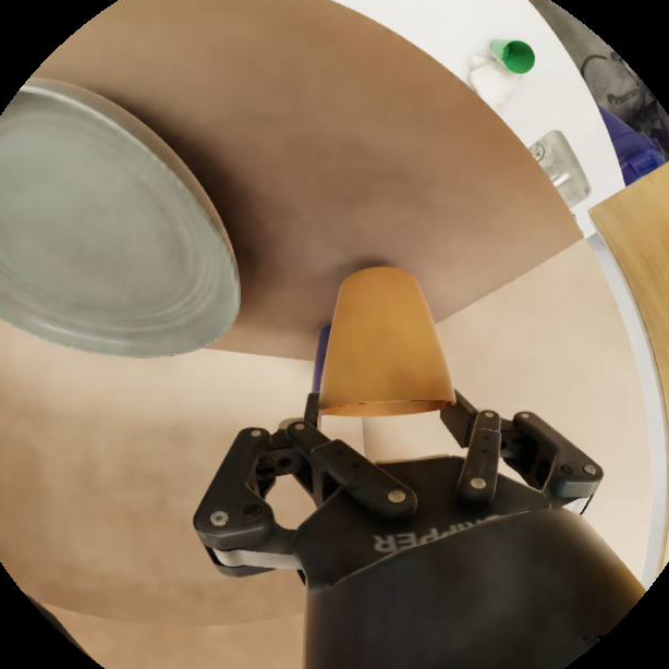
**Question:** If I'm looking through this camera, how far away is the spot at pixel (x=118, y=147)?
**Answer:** It's roughly 70 millimeters from the lens.

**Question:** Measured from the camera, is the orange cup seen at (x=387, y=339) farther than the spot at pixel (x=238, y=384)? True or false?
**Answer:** false

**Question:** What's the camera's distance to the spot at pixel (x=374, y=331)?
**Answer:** I'd estimate 131 millimeters.

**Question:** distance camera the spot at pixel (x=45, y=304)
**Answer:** The spot at pixel (x=45, y=304) sits about 150 millimeters away.

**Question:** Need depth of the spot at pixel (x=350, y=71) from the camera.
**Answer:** Depth: 66 millimeters.

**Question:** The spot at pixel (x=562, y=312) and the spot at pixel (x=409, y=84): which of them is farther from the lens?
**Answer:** The spot at pixel (x=562, y=312) is deeper.

